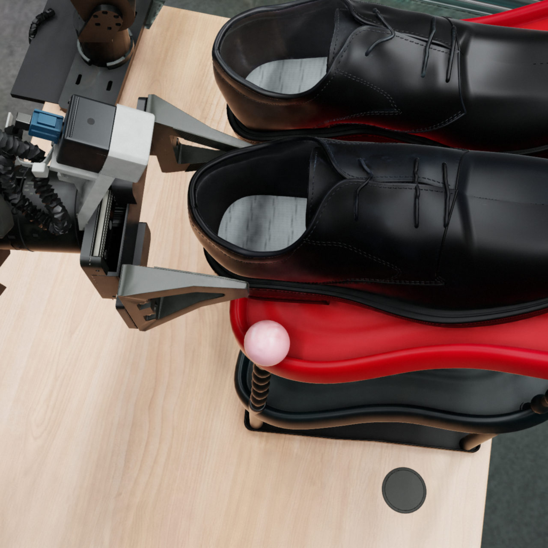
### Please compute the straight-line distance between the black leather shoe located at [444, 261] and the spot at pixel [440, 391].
Around 256 mm

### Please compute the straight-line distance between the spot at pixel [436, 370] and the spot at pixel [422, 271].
Around 252 mm

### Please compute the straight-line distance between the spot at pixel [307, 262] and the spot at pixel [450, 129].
Around 131 mm

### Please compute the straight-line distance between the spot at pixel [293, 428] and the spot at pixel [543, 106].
Around 380 mm

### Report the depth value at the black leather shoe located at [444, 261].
Around 446 mm

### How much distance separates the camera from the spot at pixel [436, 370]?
Around 681 mm

